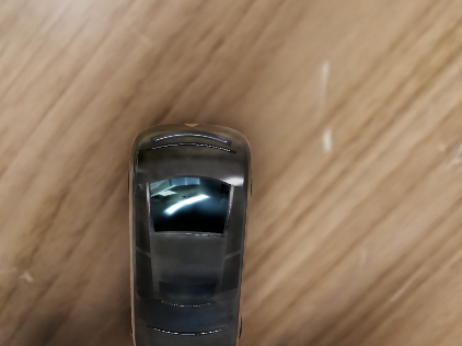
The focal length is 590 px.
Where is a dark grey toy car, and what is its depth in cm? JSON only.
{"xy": [209, 163], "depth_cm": 14.3}
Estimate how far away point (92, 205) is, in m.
0.162
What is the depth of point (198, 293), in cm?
15.0
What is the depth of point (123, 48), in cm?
14.6
